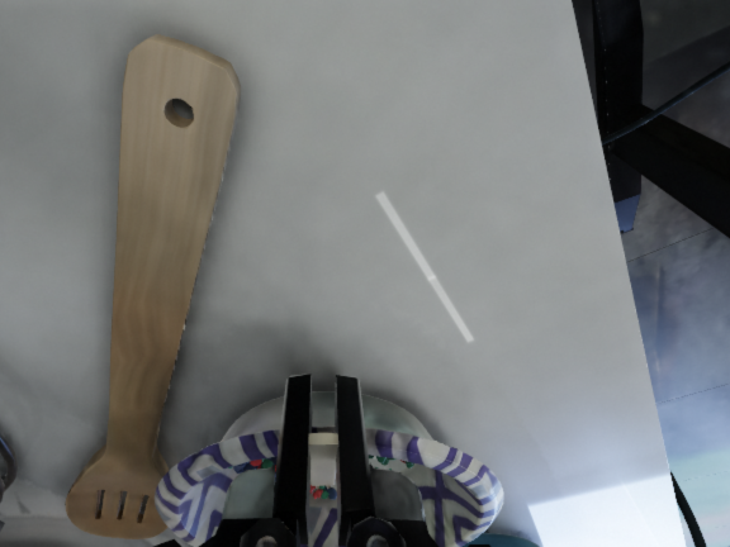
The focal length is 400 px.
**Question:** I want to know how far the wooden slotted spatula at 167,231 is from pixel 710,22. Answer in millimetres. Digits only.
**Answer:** 1227

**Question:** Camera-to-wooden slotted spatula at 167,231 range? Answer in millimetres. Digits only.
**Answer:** 108

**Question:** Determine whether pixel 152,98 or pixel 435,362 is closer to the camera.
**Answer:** pixel 152,98

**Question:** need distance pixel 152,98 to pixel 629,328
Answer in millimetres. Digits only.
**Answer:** 178

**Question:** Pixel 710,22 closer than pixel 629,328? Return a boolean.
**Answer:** false

